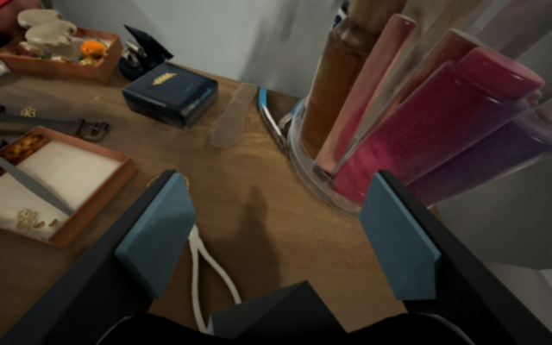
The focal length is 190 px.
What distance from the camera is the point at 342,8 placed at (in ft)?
0.616

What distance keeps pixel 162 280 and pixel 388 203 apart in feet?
0.286

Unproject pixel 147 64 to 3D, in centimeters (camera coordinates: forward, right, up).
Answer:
(27.9, -18.7, 15.8)

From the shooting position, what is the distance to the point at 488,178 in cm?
14.2

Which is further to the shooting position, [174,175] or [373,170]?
[373,170]

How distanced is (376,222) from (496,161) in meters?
0.123

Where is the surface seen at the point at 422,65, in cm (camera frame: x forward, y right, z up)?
(15.2, 11.6, 8.5)

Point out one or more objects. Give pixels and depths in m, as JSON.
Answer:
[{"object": "white nippers", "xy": [194, 235], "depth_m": 0.175}, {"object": "dark blue jewellery box", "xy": [182, 105], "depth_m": 0.229}, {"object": "grey tweezers", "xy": [11, 168], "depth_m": 0.156}, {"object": "round black holder", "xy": [141, 67], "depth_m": 0.269}, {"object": "beige stone", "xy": [34, 16], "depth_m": 0.229}, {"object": "magenta bottle", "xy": [406, 137], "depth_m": 0.138}]

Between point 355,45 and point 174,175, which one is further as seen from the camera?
point 355,45

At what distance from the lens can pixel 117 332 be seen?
13mm

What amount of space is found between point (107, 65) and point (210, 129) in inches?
6.62

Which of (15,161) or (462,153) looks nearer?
(462,153)

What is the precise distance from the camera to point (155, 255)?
6.4 centimetres

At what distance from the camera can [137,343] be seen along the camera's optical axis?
13mm

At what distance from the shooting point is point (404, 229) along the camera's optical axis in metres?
0.063

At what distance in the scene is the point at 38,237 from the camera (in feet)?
0.443

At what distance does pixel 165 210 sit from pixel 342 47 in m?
0.167

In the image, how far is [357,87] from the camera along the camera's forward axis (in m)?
0.140
